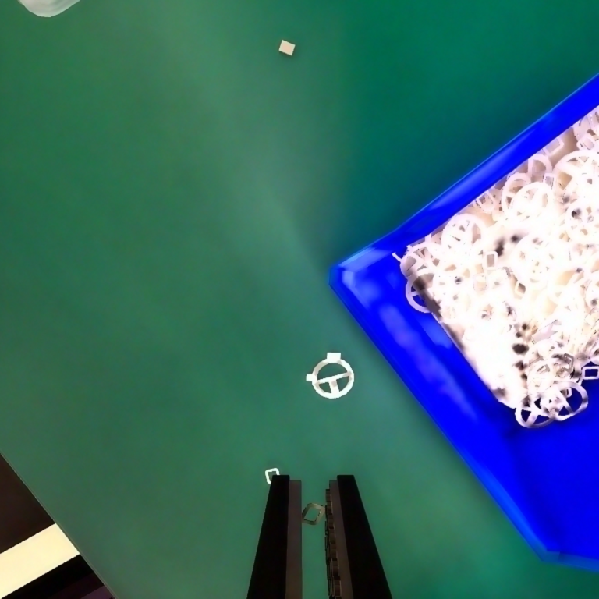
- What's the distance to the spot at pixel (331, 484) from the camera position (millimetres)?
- 100 mm or so.
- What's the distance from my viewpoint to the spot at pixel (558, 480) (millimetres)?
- Estimated at 136 mm.
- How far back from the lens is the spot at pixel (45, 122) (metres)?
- 0.139 m, roughly.
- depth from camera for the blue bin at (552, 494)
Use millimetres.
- About 135 mm.
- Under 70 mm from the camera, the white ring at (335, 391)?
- no
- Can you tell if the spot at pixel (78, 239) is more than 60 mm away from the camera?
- yes
